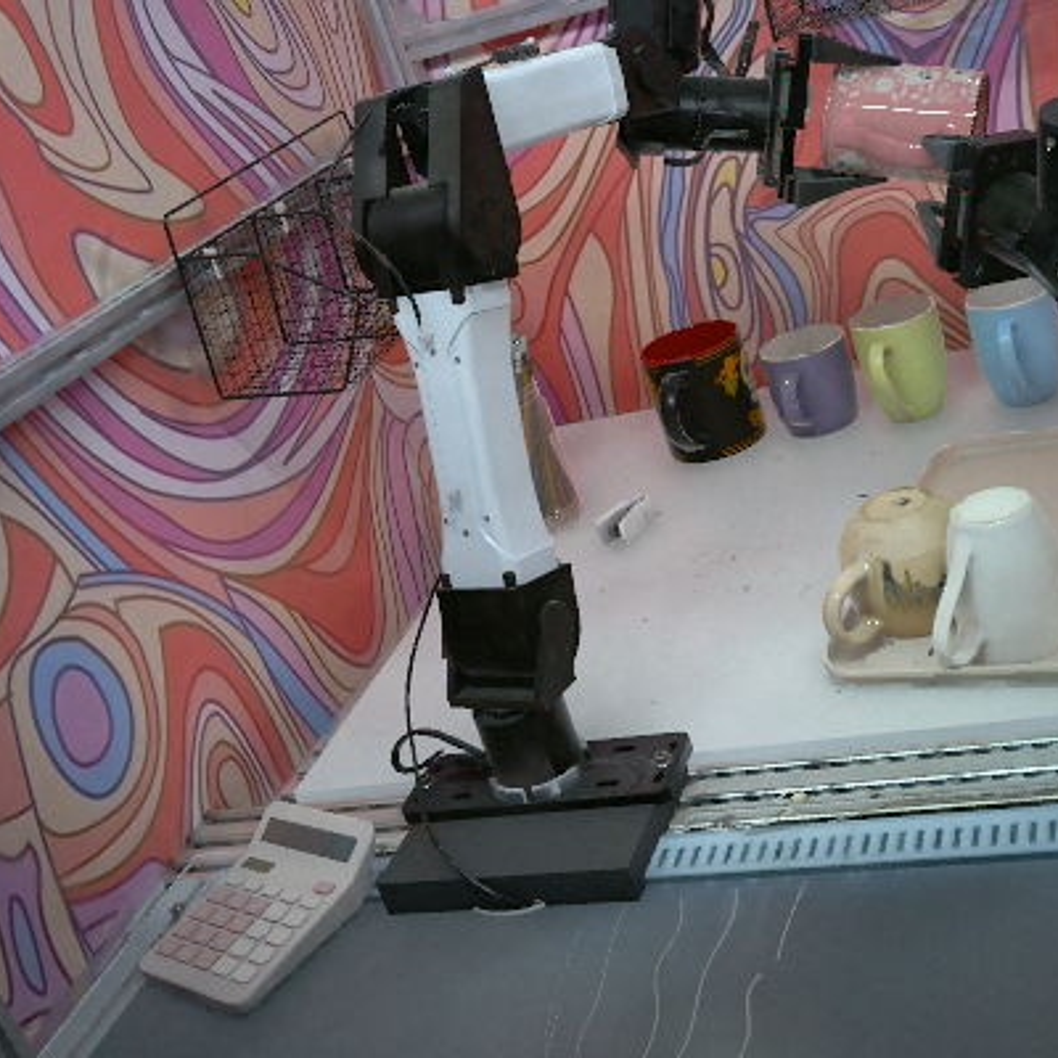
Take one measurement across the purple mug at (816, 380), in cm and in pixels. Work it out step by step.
Actual size ≈ 8.3 cm
Opposite edges: (770, 393), (853, 370)
Size in pixels = sqrt((853 - 770)^2 + (393 - 370)^2) = 86 px
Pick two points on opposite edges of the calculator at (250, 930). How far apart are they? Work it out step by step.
Actual size ≈ 15.3 cm
Opposite edges: (194, 999), (346, 817)
Size in pixels = sqrt((346 - 194)^2 + (999 - 817)^2) = 237 px
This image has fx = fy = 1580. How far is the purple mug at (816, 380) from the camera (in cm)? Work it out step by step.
Depth = focal length * actual size / size in pixels = 1580 * 8.3 / 86 = 152.5 cm
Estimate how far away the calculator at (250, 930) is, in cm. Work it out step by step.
Depth = focal length * actual size / size in pixels = 1580 * 15.3 / 237 = 102.0 cm
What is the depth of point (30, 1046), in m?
0.995
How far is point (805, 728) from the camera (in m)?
1.085
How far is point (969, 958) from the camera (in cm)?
84.4
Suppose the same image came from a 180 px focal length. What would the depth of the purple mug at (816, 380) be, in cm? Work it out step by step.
Depth = focal length * actual size / size in pixels = 180 * 8.3 / 86 = 17.4 cm
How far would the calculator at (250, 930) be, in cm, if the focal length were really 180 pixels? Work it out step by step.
Depth = focal length * actual size / size in pixels = 180 * 15.3 / 237 = 11.6 cm
